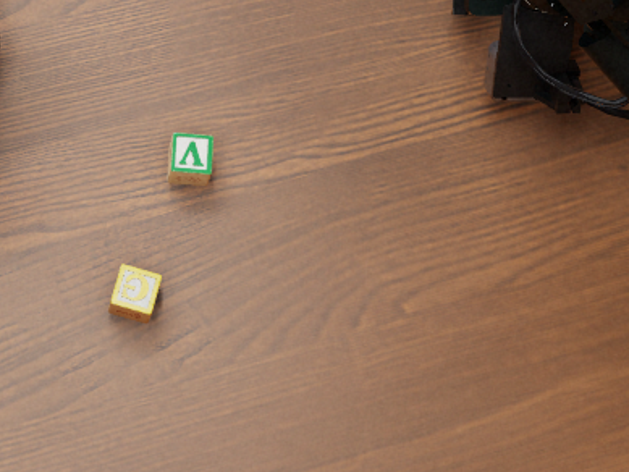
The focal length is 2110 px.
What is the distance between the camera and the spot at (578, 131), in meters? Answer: It's roughly 1.58 m from the lens.
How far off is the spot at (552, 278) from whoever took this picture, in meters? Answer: I'd say 1.55 m.
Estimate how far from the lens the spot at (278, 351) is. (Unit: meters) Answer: The spot at (278, 351) sits about 1.50 m away.
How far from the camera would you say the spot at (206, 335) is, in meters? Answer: 1.50 m, roughly.
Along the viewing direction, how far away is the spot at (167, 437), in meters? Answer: Close to 1.47 m.
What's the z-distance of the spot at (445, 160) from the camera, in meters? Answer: Depth: 1.56 m.
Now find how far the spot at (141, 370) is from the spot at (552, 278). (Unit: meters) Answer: 0.31 m
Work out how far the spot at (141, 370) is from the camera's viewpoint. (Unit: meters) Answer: The camera is 1.48 m from the spot at (141, 370).
